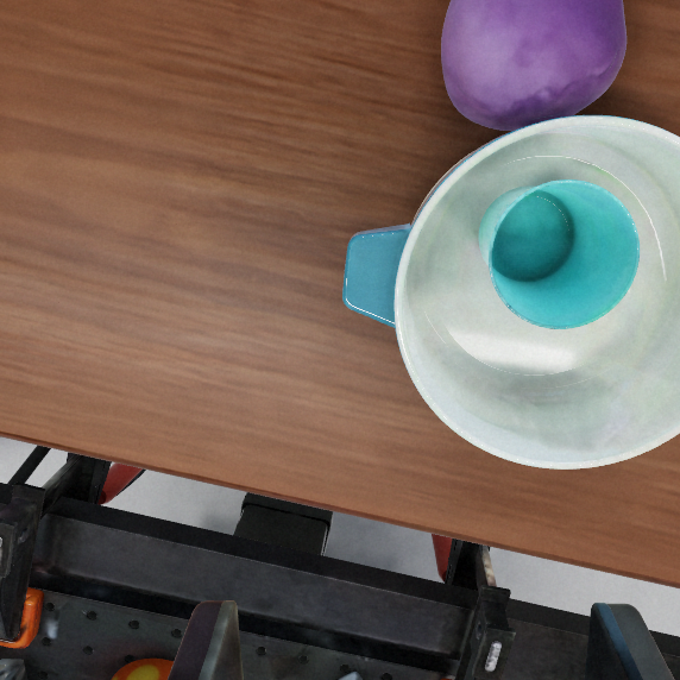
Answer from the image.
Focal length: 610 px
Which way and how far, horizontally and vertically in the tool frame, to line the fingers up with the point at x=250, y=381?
To center the point at x=250, y=381 on the tool axis, the gripper moves 6.7cm to the left and 2.2cm down.
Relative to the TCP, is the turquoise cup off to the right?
yep
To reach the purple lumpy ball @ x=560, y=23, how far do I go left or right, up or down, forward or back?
The displacement from the fingertips to the purple lumpy ball @ x=560, y=23 in the end-effector frame is 5.0cm to the right, 12.2cm up and 11.3cm forward.
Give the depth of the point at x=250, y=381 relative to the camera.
The range from the camera to the point at x=250, y=381 is 28.6cm.
